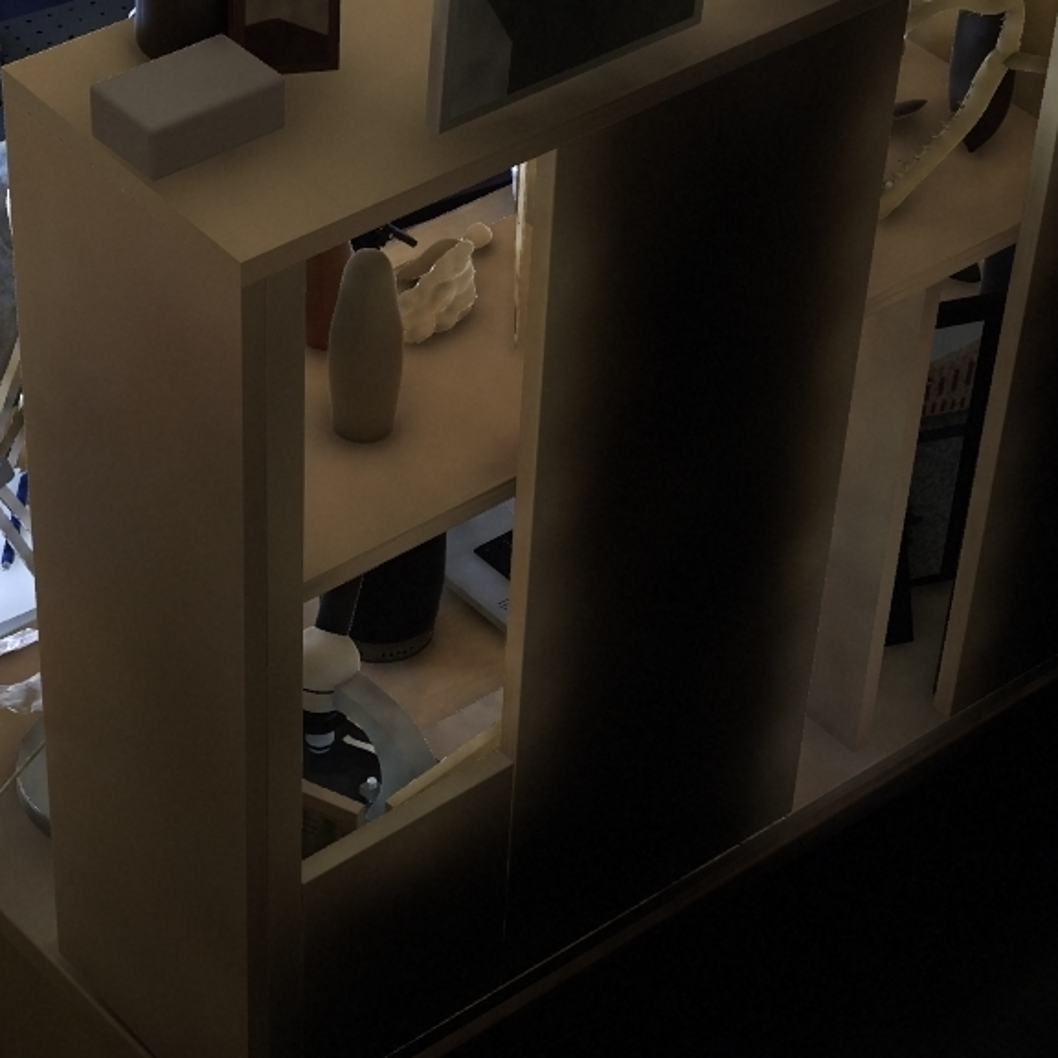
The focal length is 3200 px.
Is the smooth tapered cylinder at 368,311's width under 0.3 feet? yes
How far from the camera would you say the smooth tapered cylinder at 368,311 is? around 6.5 feet
